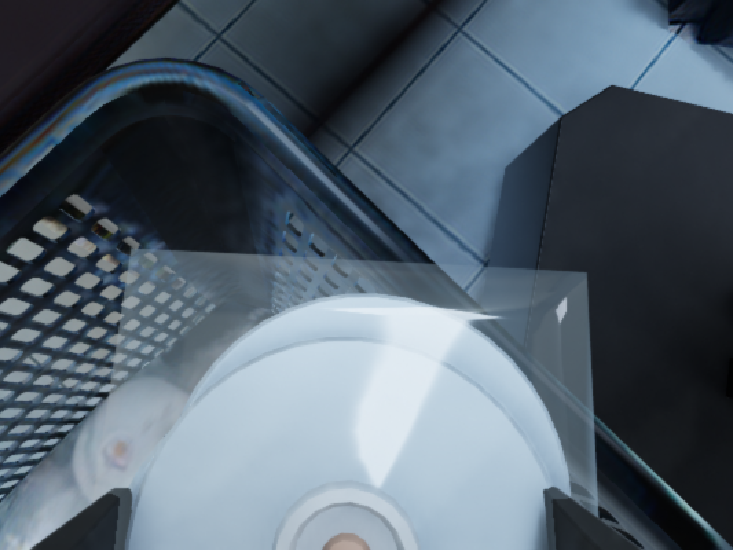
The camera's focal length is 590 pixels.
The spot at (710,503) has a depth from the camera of 0.730 metres.
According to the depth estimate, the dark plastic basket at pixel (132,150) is 0.232 metres from the camera.
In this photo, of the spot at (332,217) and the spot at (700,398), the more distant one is the spot at (700,398).
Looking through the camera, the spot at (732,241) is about 0.781 metres away.
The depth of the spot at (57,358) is 0.318 metres.
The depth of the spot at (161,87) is 0.203 metres.
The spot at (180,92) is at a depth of 0.204 metres.
